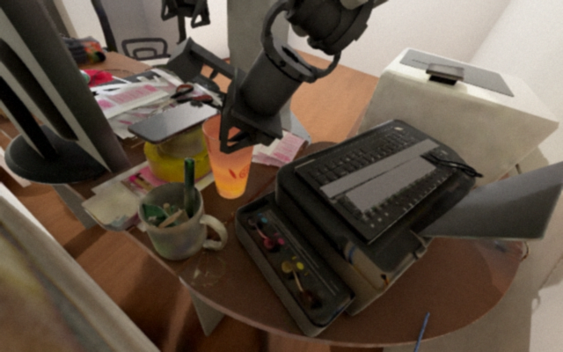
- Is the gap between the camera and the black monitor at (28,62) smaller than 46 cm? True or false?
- true
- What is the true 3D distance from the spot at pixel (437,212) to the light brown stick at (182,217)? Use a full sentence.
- The estimated distance from the light brown stick at (182,217) to the spot at pixel (437,212) is 38.3 cm.
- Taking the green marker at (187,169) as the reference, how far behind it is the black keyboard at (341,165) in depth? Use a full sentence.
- In this image, the black keyboard at (341,165) is behind the green marker at (187,169) by roughly 5.5 cm.
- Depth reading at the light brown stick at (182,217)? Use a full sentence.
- The photo places the light brown stick at (182,217) at a depth of 33.1 cm.
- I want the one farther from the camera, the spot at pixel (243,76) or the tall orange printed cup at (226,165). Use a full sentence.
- In terms of distance to the camera, between the spot at pixel (243,76) and the tall orange printed cup at (226,165) the larger belongs to the tall orange printed cup at (226,165).
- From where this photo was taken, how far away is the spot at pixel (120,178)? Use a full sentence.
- The photo places the spot at pixel (120,178) at a depth of 44.6 cm.
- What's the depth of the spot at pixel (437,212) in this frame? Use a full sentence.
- The distance from the camera to the spot at pixel (437,212) is 33.8 cm.
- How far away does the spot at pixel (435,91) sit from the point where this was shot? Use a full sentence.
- The distance between the lens and the spot at pixel (435,91) is 52.3 cm.
